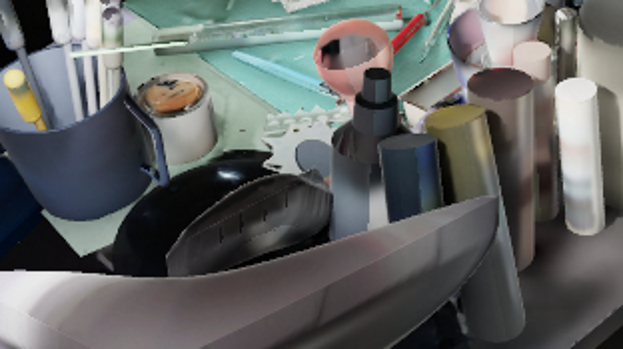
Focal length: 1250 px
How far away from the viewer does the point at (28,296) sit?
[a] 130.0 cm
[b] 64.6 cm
b
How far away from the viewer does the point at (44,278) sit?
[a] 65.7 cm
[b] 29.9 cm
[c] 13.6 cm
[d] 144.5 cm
a
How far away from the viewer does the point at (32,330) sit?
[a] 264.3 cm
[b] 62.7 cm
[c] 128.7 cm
b
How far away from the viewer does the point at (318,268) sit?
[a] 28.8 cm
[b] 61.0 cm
b
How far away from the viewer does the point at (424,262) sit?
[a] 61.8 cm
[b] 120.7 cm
a
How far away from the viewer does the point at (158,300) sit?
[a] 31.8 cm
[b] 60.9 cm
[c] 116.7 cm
b
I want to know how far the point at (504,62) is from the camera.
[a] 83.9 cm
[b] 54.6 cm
a
